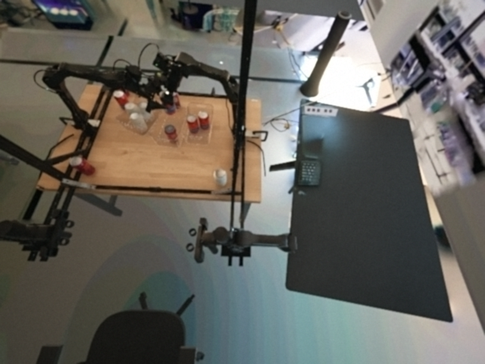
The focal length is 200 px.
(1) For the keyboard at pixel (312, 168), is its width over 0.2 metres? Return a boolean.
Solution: false
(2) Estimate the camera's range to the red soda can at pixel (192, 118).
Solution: 1.174 metres
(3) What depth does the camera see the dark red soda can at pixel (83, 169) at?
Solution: 1.039 metres
